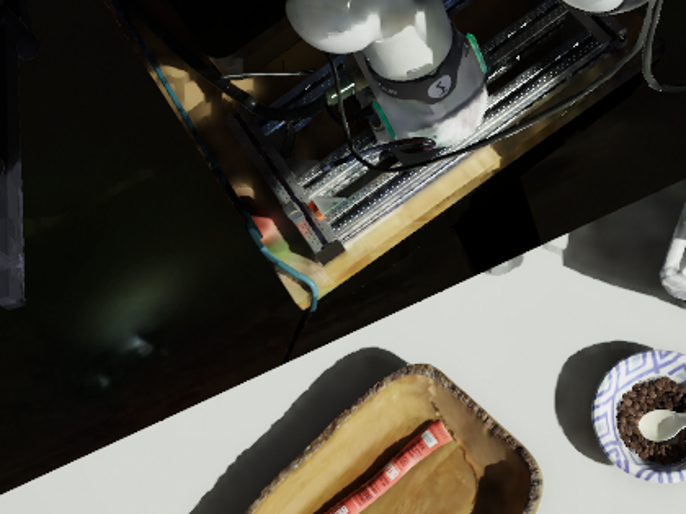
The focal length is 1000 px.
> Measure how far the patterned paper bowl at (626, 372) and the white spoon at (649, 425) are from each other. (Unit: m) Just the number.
0.06
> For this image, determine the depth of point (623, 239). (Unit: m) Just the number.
1.25
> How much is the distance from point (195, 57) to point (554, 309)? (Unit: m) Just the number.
0.68
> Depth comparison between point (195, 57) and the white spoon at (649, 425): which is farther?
point (195, 57)
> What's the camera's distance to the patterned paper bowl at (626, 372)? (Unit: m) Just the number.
1.15
